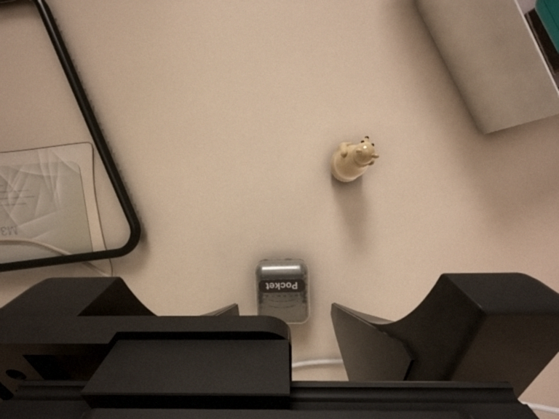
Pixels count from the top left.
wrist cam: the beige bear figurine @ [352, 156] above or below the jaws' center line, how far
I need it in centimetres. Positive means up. 10.3
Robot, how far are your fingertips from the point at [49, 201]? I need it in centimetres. 20.2
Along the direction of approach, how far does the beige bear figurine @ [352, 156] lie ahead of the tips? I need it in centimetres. 2.2
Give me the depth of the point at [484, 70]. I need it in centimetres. 13.2
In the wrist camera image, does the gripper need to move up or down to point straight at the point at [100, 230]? up
